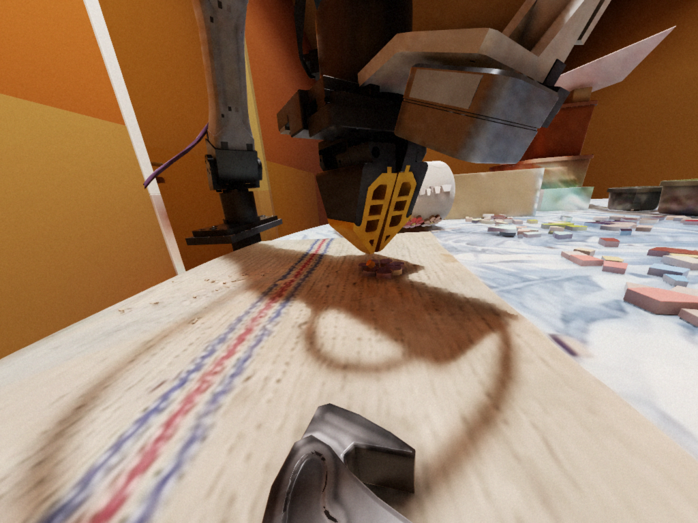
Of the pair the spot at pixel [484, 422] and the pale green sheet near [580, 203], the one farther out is the pale green sheet near [580, 203].
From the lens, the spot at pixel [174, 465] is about 5.7 cm away.
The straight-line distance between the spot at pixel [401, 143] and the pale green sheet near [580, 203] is 53.2 cm.
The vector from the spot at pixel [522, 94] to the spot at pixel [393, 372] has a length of 9.8 cm.
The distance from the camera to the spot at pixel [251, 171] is 39.4 cm.
